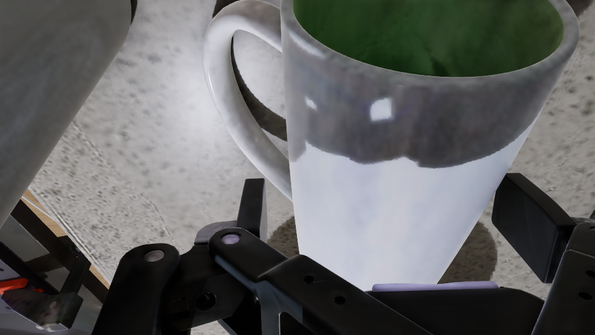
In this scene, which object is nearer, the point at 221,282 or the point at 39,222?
the point at 221,282

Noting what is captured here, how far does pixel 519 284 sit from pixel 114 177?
0.938 feet

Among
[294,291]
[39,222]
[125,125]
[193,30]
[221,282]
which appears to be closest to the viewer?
[294,291]

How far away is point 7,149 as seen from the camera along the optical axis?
100 millimetres

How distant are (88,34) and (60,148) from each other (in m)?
0.122

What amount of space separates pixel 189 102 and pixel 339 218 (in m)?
0.104

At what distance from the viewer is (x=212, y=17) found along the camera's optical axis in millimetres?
176

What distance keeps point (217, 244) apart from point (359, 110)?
5.0 cm

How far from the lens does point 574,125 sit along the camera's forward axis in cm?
20.4

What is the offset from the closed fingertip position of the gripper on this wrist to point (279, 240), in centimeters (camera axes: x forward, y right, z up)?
(11.2, -4.3, -4.2)

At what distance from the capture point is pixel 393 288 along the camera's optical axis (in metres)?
0.097

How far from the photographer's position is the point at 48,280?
1.518 feet

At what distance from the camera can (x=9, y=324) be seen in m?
0.551

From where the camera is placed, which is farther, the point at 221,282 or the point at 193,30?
the point at 193,30

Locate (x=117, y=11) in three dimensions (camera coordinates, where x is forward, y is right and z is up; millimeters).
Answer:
(155, -66, 57)

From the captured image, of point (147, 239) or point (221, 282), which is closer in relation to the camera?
point (221, 282)

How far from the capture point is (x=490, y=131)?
0.108 metres

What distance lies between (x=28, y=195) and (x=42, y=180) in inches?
63.69

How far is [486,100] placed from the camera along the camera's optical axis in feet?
0.325

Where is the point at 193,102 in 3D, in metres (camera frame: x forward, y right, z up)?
(0.207, -0.051, 0.032)

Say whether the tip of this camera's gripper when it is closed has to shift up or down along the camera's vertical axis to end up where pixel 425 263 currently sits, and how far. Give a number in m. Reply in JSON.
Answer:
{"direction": "down", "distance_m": 0.029}

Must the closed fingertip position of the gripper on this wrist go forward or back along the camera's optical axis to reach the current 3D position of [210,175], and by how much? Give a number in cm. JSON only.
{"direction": "forward", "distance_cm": 7.2}

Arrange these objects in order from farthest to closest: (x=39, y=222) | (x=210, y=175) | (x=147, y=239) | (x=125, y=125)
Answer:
(x=39, y=222)
(x=147, y=239)
(x=210, y=175)
(x=125, y=125)

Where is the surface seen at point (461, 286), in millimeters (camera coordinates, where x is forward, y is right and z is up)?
(98, 38, -28)

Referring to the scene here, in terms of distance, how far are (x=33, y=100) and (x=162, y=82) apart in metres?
0.094

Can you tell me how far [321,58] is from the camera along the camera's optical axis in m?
0.106

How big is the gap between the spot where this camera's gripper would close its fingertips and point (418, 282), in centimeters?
4.5
